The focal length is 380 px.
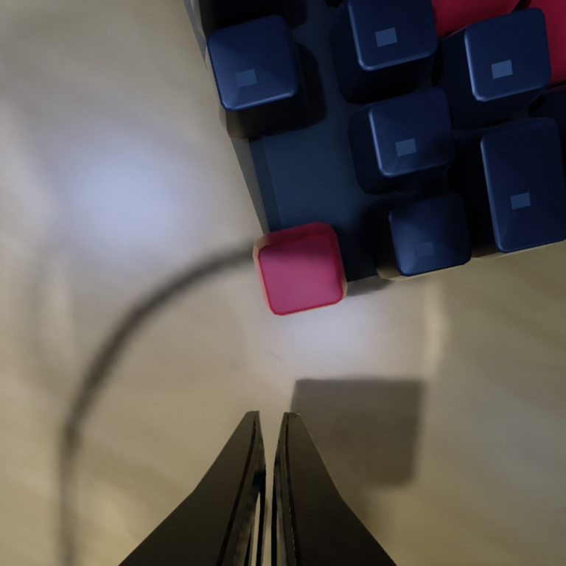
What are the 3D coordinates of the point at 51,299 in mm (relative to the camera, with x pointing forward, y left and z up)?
(118, 73, -5)

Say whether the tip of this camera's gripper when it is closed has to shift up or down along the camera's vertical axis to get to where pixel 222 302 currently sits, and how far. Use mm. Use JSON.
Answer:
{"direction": "up", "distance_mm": 32}

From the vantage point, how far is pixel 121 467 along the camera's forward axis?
0.126m

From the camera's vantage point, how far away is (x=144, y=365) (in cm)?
12.0

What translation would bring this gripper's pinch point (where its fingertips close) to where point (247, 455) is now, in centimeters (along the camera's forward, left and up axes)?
(-2.3, 0.3, 0.5)

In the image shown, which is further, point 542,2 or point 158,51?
point 158,51

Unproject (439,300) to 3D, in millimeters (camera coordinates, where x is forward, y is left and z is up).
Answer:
(114, -48, -5)

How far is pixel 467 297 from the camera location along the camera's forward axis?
11.4cm

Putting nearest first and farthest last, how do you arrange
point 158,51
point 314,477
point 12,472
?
point 314,477, point 158,51, point 12,472

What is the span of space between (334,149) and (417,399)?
0.082m

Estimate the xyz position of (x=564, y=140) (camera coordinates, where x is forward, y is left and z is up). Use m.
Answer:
(0.075, -0.056, 0.029)

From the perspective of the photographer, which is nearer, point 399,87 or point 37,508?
point 399,87

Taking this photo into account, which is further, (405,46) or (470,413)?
(470,413)

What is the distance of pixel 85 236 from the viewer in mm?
115

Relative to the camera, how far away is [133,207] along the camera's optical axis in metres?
0.113

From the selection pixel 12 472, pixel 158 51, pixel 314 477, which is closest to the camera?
pixel 314 477

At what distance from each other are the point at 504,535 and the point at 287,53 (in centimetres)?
15.6

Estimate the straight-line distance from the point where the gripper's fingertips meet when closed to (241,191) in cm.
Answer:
6.8

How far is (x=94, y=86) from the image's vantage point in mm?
108

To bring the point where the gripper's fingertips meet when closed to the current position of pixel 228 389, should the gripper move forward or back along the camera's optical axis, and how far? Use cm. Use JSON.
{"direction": "forward", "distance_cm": 2.7}

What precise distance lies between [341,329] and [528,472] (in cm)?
7.7

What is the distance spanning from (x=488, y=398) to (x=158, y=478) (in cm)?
11.1

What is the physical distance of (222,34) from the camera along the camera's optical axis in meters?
0.065

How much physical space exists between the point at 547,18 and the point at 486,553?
15.3cm

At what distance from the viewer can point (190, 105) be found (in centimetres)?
10.8

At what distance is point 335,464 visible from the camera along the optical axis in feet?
0.405

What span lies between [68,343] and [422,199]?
0.112 meters
